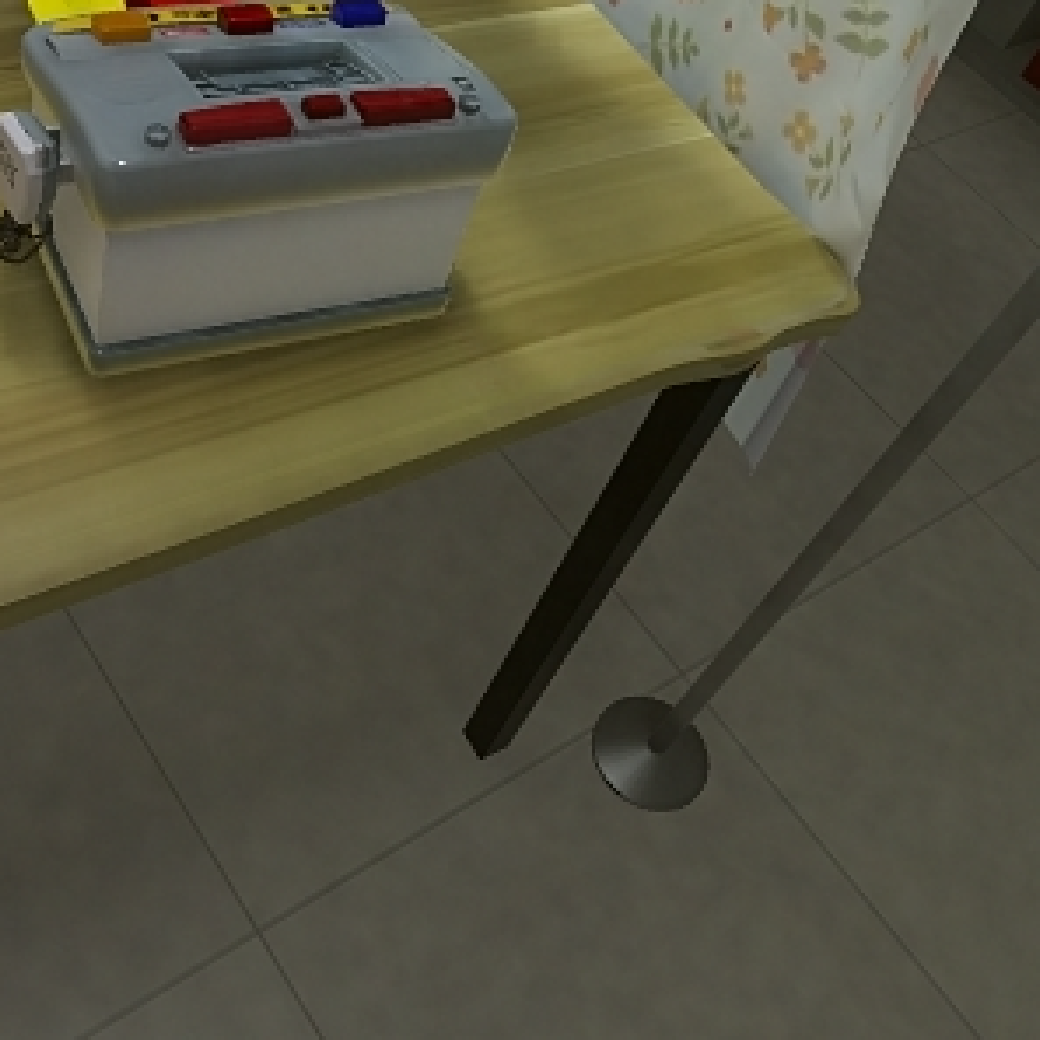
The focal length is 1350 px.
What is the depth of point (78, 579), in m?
0.66
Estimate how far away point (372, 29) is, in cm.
76.5
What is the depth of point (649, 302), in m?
0.89
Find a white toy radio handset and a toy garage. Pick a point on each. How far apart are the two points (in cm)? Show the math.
White toy radio handset: pixel (19, 138), depth ≈ 64.8 cm
Toy garage: pixel (257, 138), depth ≈ 65.3 cm
Gap across the image ≈ 11.4 cm
Depth gap = 65.3 - 64.8 = 0.5 cm
Total distance = sqrt(gap across the image^2 + depth gap^2) = sqrt(11.4^2 + 0.5^2) = 11.4 cm
